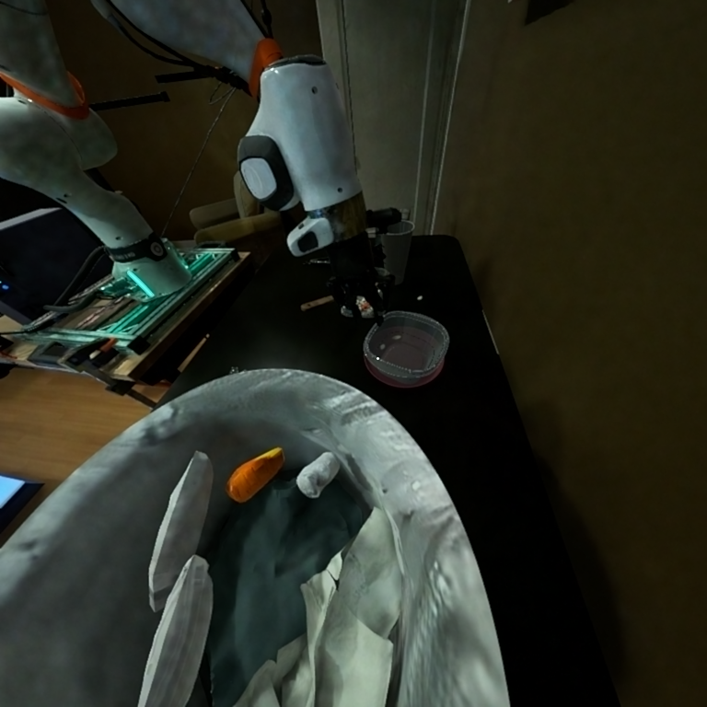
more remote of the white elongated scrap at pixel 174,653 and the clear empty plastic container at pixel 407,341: The clear empty plastic container.
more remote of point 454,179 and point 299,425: Point 454,179.
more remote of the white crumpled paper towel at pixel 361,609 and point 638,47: Point 638,47.
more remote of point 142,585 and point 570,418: Point 570,418.
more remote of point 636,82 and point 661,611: Point 636,82.
